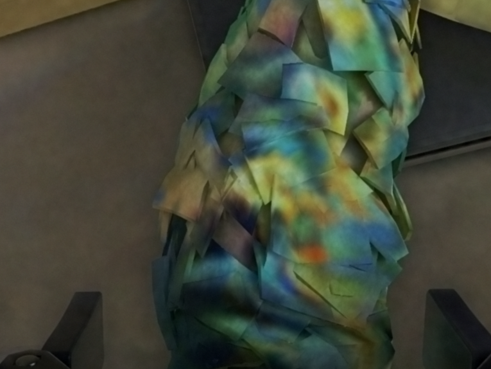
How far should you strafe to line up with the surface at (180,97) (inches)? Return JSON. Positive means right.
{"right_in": -1.2}
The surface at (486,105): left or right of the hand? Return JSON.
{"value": "right"}
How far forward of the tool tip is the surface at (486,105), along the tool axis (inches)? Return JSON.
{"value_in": 2.3}
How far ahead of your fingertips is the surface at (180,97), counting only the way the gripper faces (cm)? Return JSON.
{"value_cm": 8.8}
